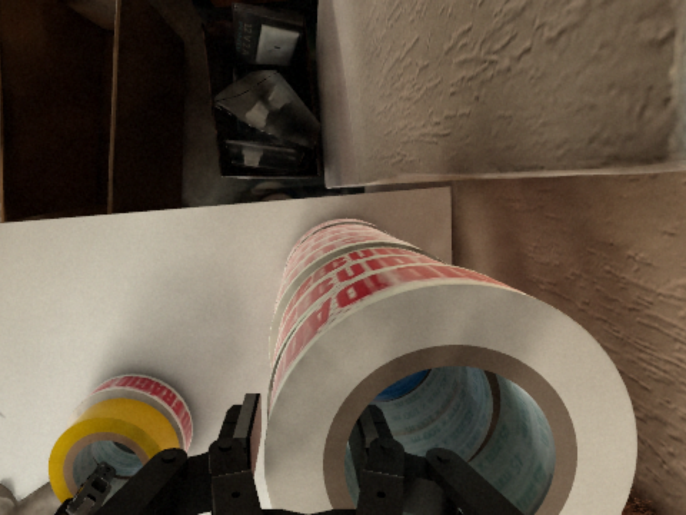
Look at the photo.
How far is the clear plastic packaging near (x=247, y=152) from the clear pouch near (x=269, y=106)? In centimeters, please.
Roughly 10.6 cm
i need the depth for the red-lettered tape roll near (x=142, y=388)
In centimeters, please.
Roughly 45.7 cm
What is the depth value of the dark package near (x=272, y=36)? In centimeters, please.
Roughly 84.8 cm
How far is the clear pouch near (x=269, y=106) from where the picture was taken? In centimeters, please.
Roughly 86.9 cm
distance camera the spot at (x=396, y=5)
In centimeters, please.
Roughly 25.3 cm
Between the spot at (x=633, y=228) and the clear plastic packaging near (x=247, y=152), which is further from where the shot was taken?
The clear plastic packaging near (x=247, y=152)
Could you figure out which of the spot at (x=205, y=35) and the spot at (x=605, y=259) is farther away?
The spot at (x=205, y=35)
